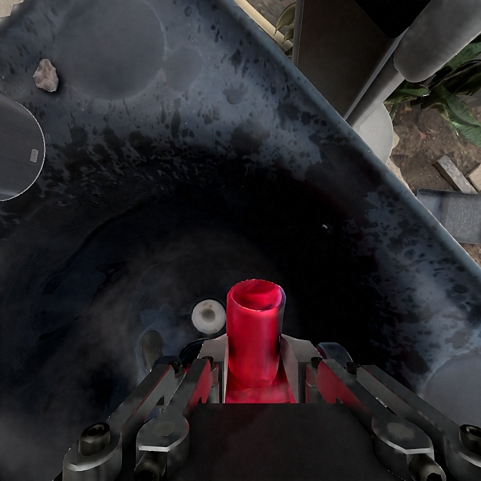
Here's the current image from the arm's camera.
the depth at the white drain ring? 40.6cm, roughly.
I'd like the distance from the camera to the grey plank. Close to 125.7cm.
Grasp planning: width of the white drain ring? Around 5.9cm, I'd say.
Compute the norm of the vector from the white drain ring near [203, 319] to the grey plank near [455, 180]. Best guess: 156.6cm.
